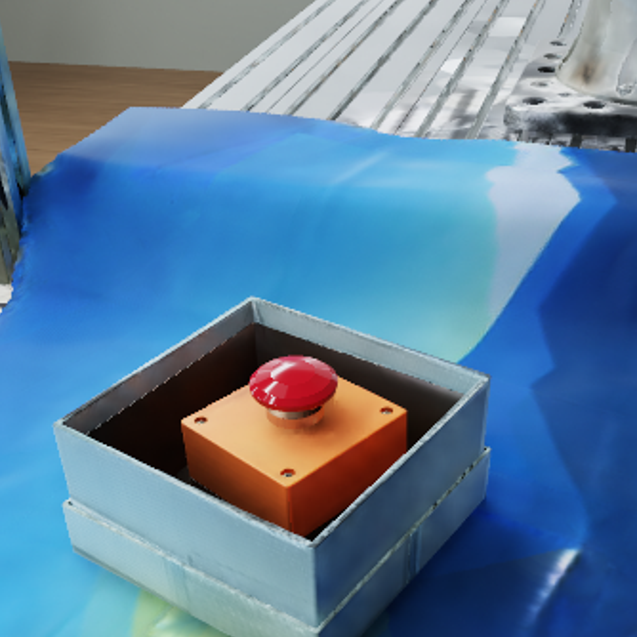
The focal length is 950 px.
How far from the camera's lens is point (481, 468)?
0.471 meters

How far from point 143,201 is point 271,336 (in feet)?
0.694

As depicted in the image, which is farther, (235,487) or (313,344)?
(313,344)

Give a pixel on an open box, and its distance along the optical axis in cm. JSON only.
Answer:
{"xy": [130, 437], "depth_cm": 46.8}

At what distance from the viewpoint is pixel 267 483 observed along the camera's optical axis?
405 millimetres

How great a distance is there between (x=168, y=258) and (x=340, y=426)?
0.934 feet

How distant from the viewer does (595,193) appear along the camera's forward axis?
24.67 inches

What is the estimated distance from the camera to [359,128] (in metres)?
0.751

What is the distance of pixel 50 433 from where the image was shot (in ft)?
1.804

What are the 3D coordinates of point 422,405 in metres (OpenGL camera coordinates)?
(0.053, -0.045, -0.483)

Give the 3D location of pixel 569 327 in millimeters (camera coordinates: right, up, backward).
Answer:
(156, -7, -605)

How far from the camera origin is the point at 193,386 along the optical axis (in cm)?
50.0

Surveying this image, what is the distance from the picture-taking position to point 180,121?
76.9cm

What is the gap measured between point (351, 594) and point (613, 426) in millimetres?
223

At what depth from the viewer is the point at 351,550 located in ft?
1.240

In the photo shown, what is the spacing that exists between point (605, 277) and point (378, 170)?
0.175 m
